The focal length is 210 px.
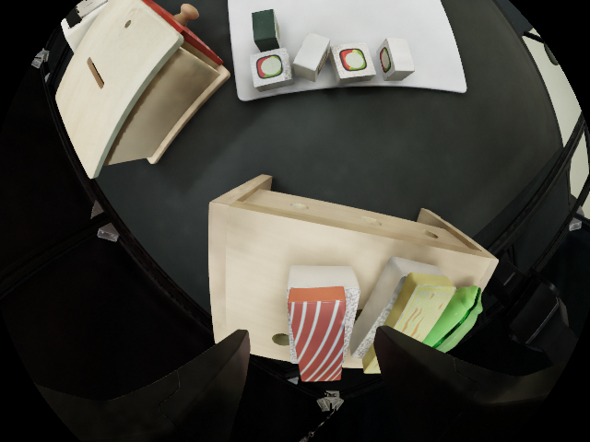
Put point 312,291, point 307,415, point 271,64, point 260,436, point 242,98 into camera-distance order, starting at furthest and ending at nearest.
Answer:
1. point 307,415
2. point 260,436
3. point 242,98
4. point 271,64
5. point 312,291

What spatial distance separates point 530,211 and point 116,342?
63.2 cm

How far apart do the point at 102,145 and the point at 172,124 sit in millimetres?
97

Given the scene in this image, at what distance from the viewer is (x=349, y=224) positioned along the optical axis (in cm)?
11.7

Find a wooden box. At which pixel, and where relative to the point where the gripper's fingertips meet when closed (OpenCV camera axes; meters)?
(107,119), offset (-0.161, -0.131, 0.037)

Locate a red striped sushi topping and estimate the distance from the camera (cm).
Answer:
(313,321), 9.0 cm

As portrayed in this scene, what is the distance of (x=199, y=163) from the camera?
22.9cm

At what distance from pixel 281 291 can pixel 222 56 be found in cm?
25.1

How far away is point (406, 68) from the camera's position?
0.454 ft

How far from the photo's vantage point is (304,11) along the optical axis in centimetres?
15.2

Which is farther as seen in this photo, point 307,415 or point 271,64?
point 307,415

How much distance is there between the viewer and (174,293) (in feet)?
0.929

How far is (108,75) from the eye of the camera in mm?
97

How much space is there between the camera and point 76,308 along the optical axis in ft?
0.486

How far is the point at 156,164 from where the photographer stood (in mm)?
232

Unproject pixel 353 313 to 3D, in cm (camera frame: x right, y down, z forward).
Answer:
(3.1, 4.9, 10.1)

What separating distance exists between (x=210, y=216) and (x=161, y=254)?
23.8 centimetres

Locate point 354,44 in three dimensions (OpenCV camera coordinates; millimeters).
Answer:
(57, -168, 147)

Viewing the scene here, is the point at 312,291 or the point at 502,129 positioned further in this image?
the point at 502,129
